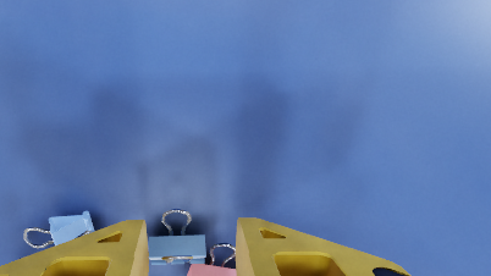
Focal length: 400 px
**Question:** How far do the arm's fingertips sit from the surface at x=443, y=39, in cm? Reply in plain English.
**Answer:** From the fingertips, the distance to the surface at x=443, y=39 comes to 6.6 cm.

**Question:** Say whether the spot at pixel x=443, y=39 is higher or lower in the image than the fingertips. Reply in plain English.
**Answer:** The spot at pixel x=443, y=39 is higher in the image.

